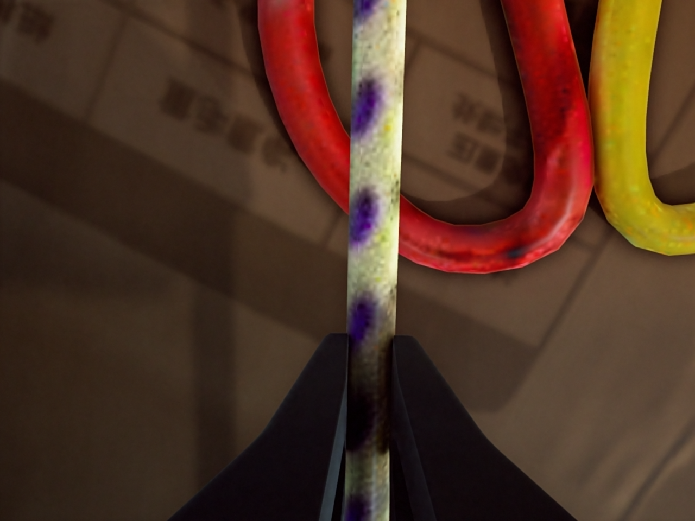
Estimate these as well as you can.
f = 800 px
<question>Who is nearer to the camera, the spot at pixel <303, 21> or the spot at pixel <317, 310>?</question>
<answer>the spot at pixel <303, 21></answer>
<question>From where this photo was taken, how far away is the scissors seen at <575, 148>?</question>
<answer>~5.6in</answer>
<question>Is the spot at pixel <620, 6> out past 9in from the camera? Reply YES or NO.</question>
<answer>NO</answer>
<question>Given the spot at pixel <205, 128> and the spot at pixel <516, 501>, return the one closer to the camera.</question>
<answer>the spot at pixel <516, 501></answer>
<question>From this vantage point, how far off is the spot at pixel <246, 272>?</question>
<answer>~6.3in</answer>
